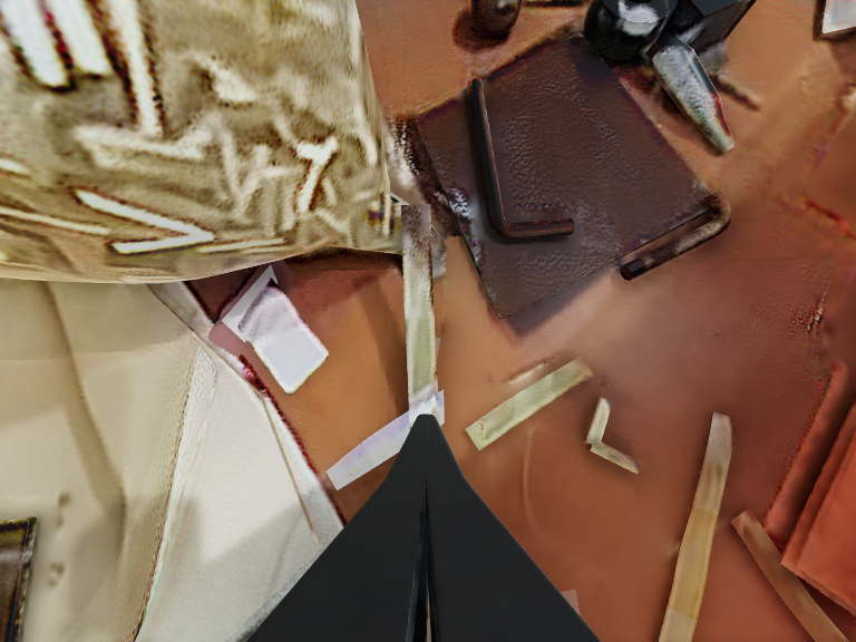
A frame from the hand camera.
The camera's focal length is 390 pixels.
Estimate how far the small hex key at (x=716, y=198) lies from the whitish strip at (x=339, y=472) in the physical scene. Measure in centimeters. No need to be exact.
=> about 16 centimeters
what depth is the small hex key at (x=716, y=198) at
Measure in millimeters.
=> about 142 millimeters
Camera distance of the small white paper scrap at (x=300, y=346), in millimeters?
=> about 138 millimeters
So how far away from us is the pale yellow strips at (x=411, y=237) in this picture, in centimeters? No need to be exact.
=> about 11 centimeters
